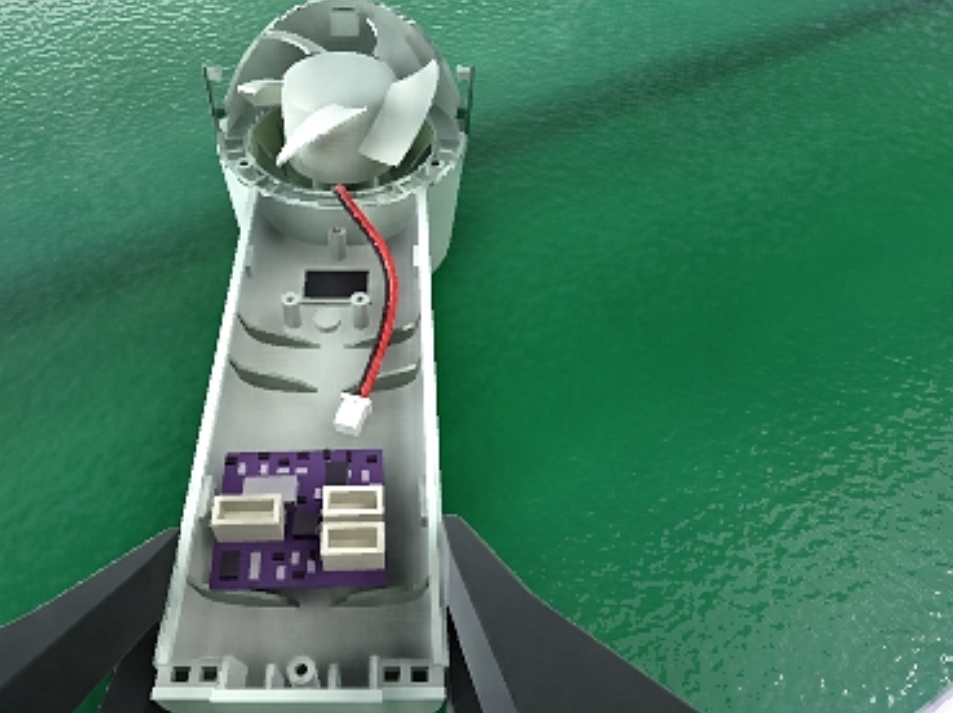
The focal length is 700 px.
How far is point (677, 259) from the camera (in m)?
0.204
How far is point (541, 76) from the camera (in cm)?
26.5
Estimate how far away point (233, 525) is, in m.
0.112
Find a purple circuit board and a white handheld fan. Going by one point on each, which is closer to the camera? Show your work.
Purple circuit board: pixel (293, 517), depth ≈ 11.9 cm
White handheld fan: pixel (316, 373), depth ≈ 14.9 cm
Depths: 11.9 < 14.9
Closer to the camera: purple circuit board
